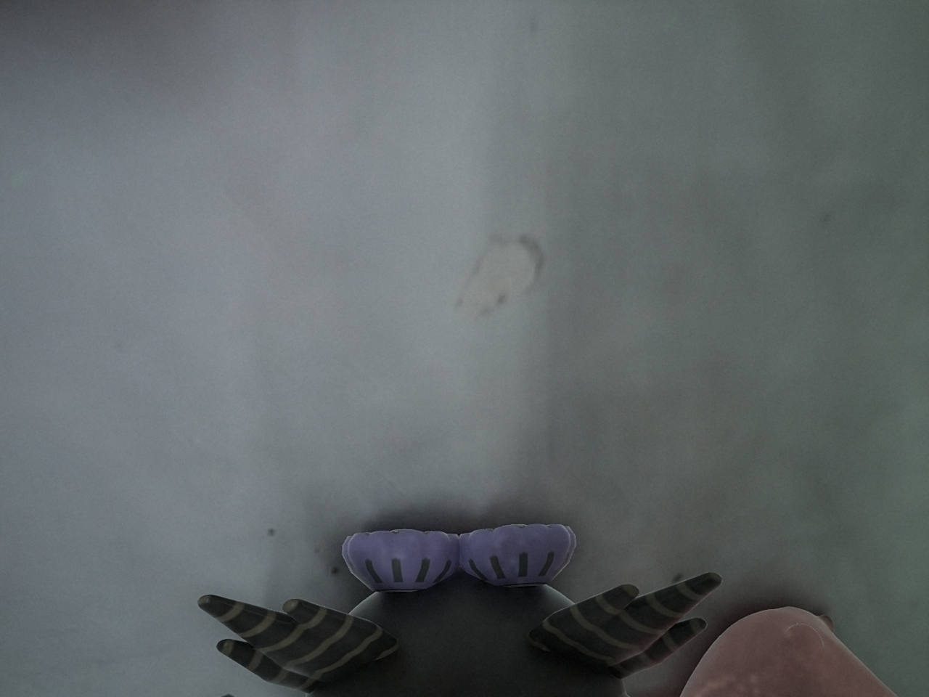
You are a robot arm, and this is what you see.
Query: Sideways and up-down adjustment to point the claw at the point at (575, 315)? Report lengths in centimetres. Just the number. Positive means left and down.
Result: (-1.2, -4.6)
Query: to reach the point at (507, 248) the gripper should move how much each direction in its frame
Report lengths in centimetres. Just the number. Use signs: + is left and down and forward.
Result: (-0.4, -5.5, 1.6)
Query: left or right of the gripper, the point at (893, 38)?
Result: right
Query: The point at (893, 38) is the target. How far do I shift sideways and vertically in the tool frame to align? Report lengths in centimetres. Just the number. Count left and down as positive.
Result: (-4.2, -7.5)
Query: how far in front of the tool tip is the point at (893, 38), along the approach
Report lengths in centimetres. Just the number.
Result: 2.2
